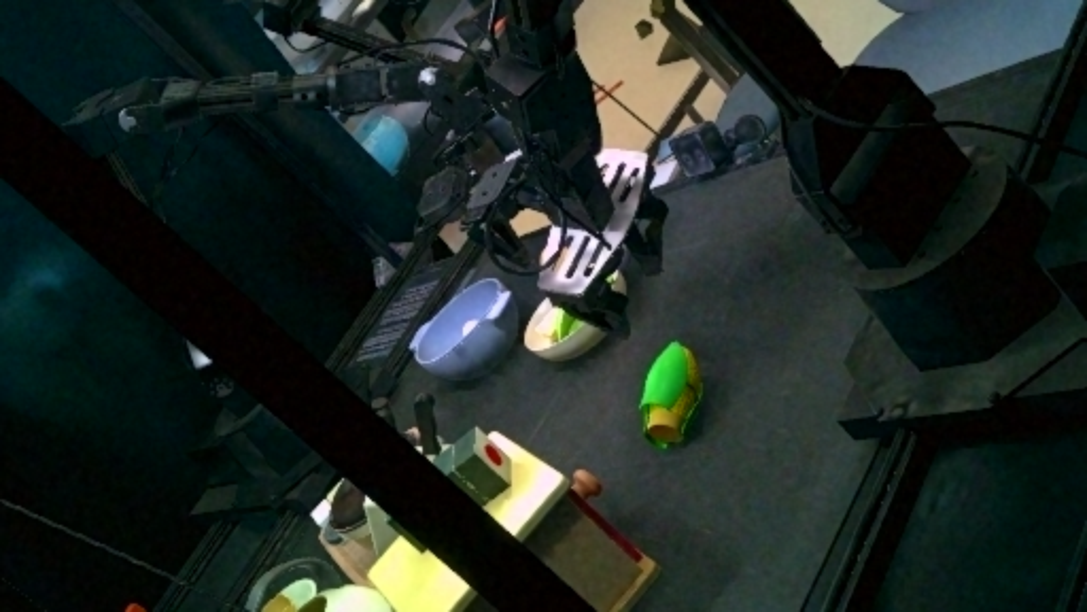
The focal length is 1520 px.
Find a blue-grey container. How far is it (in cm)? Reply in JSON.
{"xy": [480, 353], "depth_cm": 154.3}
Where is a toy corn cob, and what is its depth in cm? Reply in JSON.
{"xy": [659, 428], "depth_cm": 119.0}
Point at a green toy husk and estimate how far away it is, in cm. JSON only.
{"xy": [663, 389], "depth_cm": 119.2}
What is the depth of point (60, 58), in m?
1.774
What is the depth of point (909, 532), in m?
0.939
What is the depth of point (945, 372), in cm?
95.9
